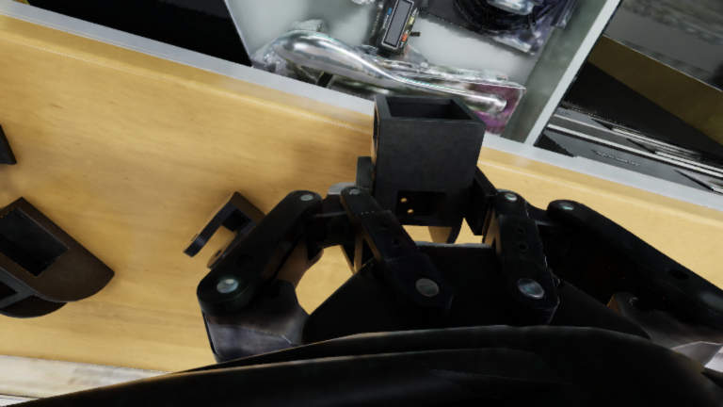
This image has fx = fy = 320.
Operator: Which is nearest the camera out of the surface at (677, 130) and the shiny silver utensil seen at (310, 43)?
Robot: The shiny silver utensil seen at (310, 43)
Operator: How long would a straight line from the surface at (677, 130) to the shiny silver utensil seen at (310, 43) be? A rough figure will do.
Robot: Approximately 157 cm
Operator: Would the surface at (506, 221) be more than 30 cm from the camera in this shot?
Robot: No
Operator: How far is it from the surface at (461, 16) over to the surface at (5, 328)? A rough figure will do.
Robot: Approximately 51 cm
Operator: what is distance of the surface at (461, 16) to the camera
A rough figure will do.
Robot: Approximately 30 cm
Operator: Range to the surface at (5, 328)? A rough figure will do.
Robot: Approximately 30 cm
